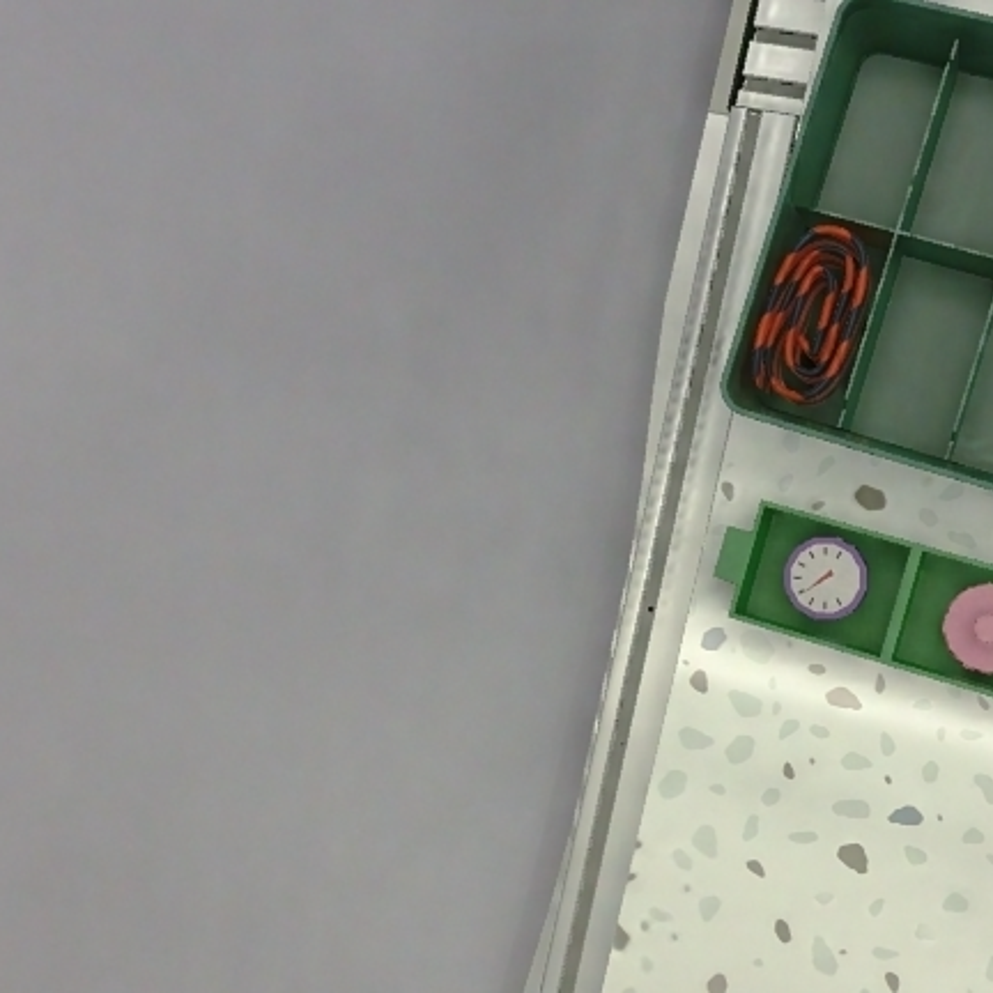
Q1. How wide does the hand have to open to take the round purple dial?
A1. 4.6 centimeters

Q2. Longest side of the rolled red striped cloth at (x=826, y=253) — how long?
A2. 9.6 centimeters

Q3. Tell me how far it is between the pink lid at (x=987, y=635) and the green divided box at (x=989, y=171).
A3. 26.3 centimeters

